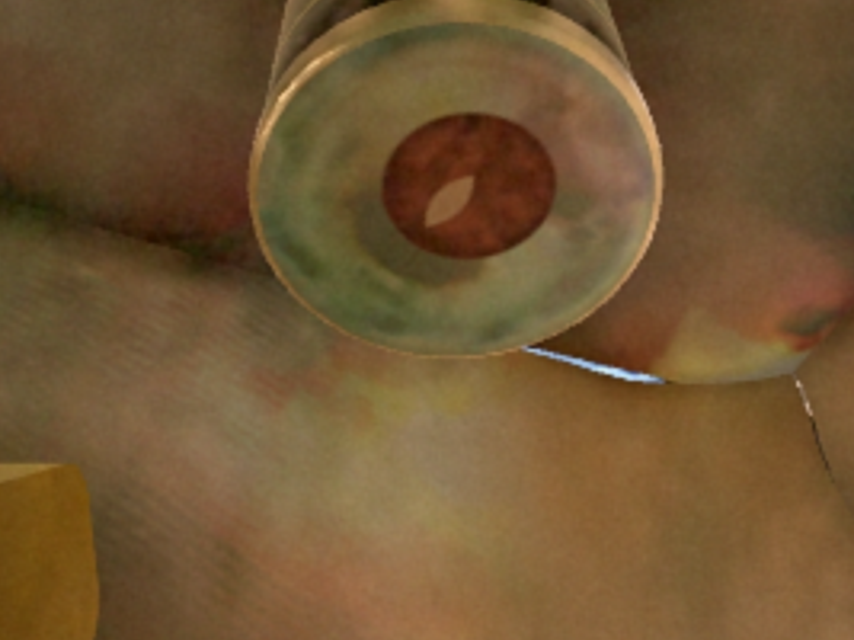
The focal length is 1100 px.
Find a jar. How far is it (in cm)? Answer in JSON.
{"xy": [487, 177], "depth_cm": 12.7}
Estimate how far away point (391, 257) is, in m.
0.133
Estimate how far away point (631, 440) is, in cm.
21.7
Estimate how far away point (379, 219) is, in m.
0.130
